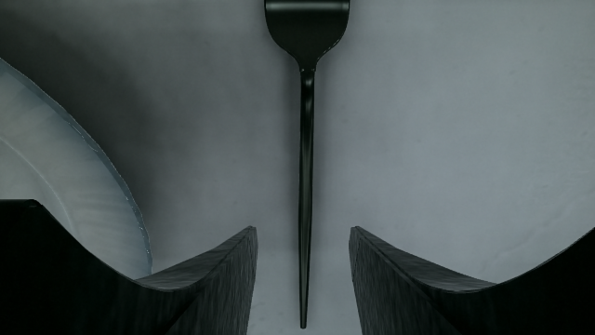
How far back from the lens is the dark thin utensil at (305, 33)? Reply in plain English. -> It's 13.3 centimetres away.
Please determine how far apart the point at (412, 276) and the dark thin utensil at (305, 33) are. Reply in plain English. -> That's roughly 8.9 centimetres.
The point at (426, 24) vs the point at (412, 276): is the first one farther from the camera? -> Yes.
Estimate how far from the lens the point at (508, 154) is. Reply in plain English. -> The camera is 17.0 centimetres from the point at (508, 154).
